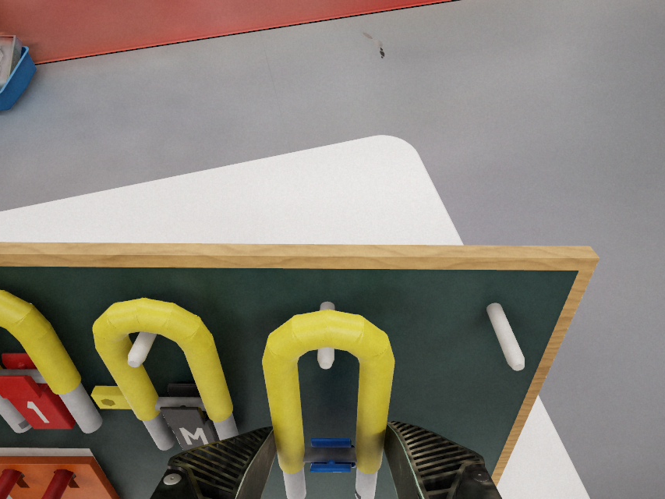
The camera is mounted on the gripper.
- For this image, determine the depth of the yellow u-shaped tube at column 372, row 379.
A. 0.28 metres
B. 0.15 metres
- B
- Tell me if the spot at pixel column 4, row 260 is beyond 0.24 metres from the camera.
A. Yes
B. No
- B
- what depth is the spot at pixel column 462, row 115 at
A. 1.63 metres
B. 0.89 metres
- A
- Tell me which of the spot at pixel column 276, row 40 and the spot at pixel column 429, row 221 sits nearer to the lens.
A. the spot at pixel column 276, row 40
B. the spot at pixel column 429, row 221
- B
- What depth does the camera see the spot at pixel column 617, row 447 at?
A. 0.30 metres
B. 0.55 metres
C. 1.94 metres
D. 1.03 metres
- D
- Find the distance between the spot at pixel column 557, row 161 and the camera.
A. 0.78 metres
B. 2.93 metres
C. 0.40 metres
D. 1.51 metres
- D
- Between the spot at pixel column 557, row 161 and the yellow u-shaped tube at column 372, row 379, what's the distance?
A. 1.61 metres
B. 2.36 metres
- A
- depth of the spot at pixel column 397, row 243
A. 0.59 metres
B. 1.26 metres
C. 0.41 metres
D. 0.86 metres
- C
